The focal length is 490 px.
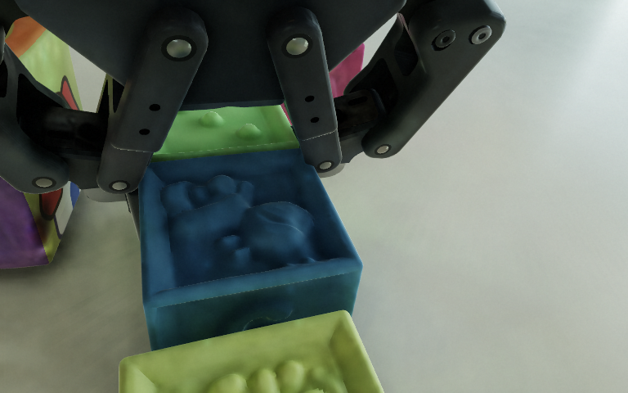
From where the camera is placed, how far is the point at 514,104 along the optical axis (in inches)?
13.36

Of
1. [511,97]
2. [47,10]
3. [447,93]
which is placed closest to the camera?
[47,10]

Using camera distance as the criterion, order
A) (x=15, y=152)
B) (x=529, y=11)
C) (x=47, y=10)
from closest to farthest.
(x=47, y=10) < (x=15, y=152) < (x=529, y=11)

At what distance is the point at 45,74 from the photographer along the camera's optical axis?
0.18 m

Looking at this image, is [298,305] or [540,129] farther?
[540,129]

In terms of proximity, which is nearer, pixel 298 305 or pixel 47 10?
pixel 47 10

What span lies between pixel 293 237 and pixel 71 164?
0.214ft

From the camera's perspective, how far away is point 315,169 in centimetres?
15.4

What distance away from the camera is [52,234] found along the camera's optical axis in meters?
0.19

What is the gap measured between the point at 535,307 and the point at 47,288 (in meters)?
0.19

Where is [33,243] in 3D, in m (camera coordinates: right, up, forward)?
(-0.103, -0.017, 0.178)

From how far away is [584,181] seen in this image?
270 millimetres

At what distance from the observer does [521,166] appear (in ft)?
0.91

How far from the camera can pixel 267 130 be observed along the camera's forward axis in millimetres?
175

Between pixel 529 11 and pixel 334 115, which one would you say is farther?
pixel 529 11

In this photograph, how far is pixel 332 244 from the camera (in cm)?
13.1

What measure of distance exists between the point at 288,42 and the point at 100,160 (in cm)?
6.5

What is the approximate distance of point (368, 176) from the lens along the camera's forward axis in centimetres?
25.9

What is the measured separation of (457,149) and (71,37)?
9.11 inches

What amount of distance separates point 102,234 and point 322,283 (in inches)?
4.88

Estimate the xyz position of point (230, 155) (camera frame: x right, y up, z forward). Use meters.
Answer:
(-0.027, 0.013, 0.155)

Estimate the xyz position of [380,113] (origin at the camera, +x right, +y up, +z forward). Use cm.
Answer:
(2.2, 2.7, 15.9)

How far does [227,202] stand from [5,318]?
0.333 ft
